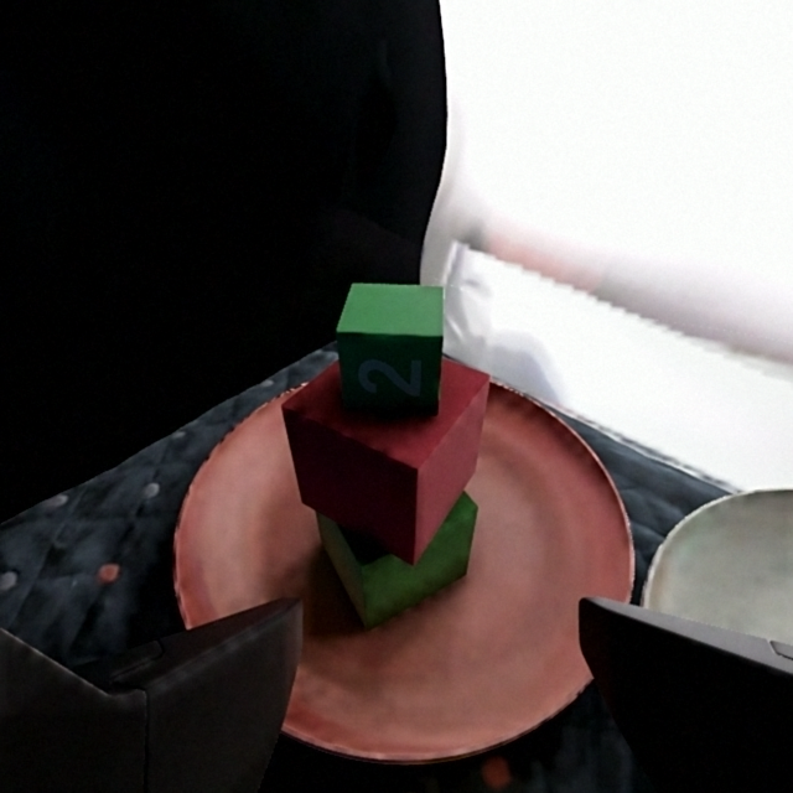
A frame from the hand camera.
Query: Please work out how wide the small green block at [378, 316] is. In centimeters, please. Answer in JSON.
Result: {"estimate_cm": 2.8}
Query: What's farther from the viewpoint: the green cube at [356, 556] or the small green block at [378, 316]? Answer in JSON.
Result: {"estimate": "green cube"}
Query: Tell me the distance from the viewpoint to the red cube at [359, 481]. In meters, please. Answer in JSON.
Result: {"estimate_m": 0.143}
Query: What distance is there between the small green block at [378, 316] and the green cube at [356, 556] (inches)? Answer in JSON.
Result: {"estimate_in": 3.3}
